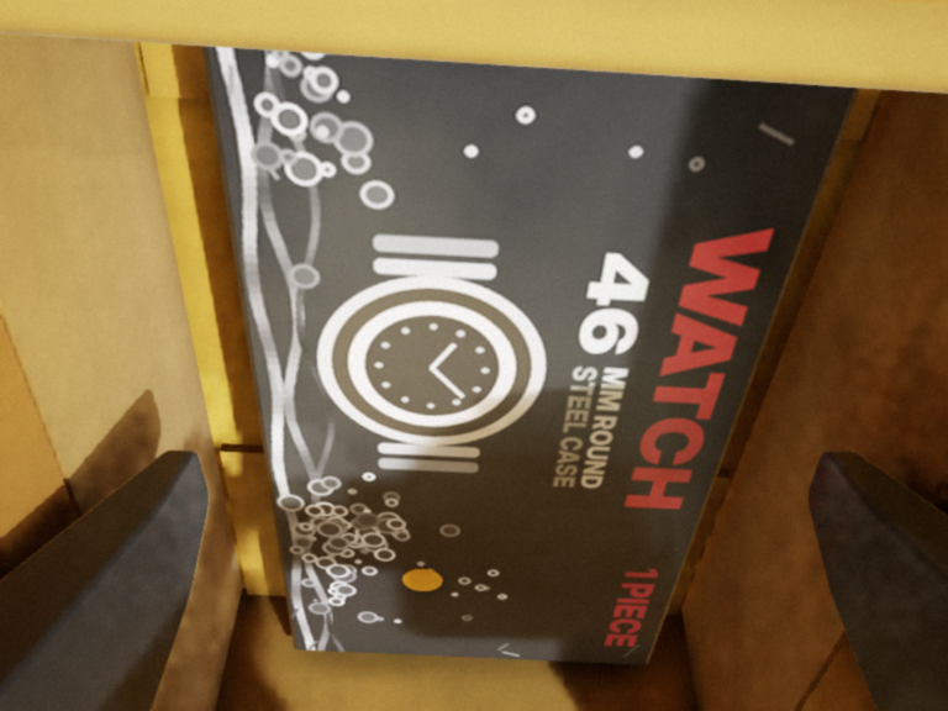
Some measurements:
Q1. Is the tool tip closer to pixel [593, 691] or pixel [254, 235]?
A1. pixel [254, 235]

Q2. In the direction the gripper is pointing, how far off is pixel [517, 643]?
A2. approximately 0.029 meters

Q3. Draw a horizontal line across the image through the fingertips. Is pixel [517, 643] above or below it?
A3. below

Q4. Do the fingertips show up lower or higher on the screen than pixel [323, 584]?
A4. higher

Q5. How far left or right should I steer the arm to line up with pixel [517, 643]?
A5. right by 0.005 meters

